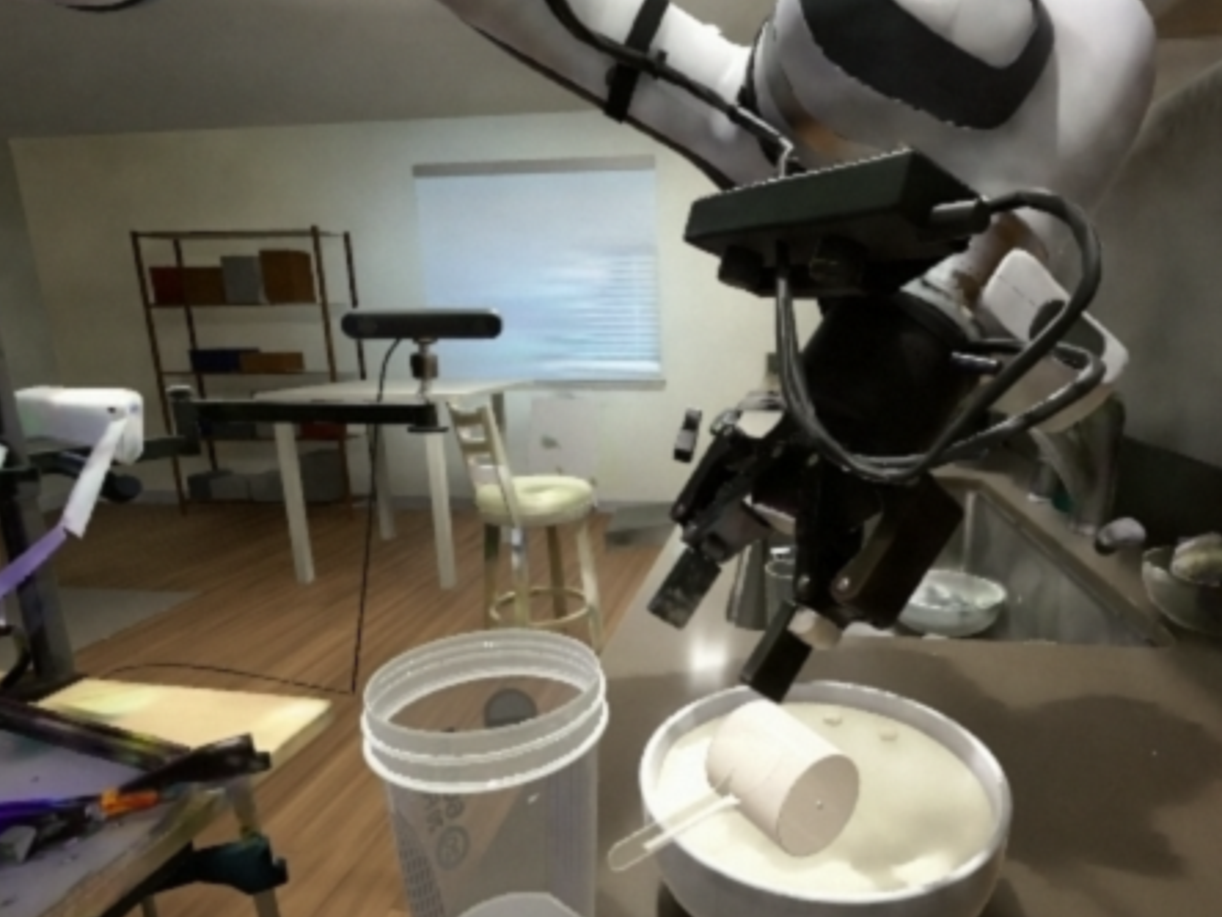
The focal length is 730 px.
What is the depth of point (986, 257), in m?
0.301
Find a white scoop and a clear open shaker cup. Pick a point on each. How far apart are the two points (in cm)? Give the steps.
White scoop: pixel (824, 783), depth ≈ 28.7 cm
Clear open shaker cup: pixel (505, 877), depth ≈ 26.3 cm
Offset across the image ≈ 12.2 cm
Depth offset = 28.7 − 26.3 = 2.4 cm
Total distance = √(offset across the image² + depth offset²) = √(12.2² + 2.4²) = 12.4 cm
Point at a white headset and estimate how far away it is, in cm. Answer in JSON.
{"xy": [97, 419], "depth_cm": 81.0}
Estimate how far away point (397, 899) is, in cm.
158.2
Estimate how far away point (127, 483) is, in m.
0.787
